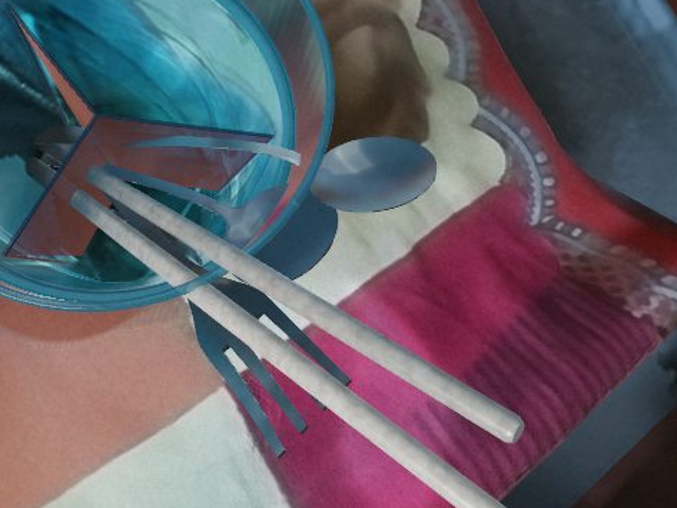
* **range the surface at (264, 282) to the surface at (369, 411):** 1.6 in
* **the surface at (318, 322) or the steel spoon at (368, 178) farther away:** The steel spoon at (368, 178)
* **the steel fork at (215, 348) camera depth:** 5.7 in
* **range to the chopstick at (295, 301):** 4.4 in
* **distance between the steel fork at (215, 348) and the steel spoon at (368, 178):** 2.8 in
